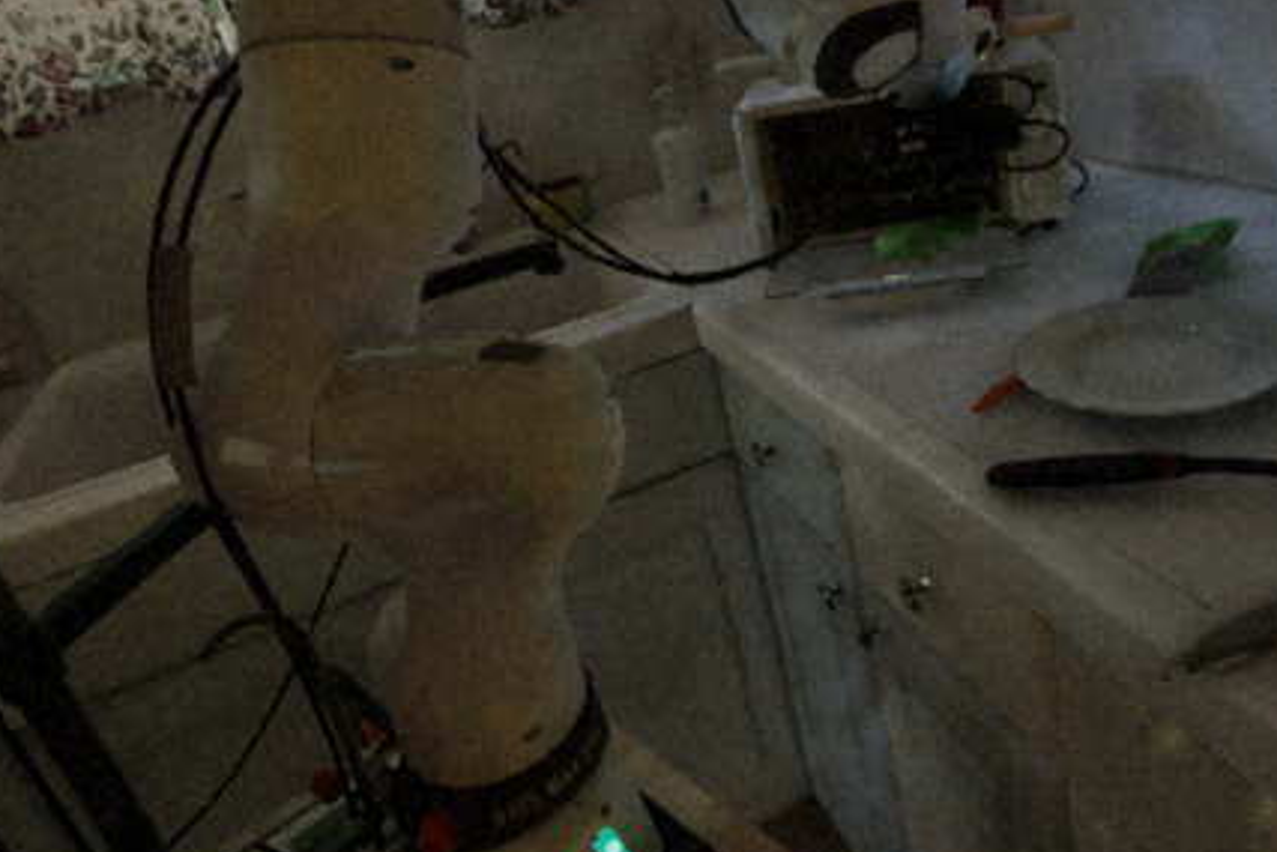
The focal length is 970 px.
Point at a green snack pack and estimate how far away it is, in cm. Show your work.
Location: (955, 225)
Edge pixels: (876, 250), (983, 227)
Size in pixels = √((983 − 876)² + (250 − 227)²) = 109 px
Physical size ≈ 11.7 cm
Depth = focal length × physical size ÷ size in pixels = 970 × 11.7 ÷ 109 = 104.1 cm
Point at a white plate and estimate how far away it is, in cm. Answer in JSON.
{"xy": [1188, 351], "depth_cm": 79.2}
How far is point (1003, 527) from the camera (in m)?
0.641
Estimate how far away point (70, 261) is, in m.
1.422
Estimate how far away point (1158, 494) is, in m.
0.639
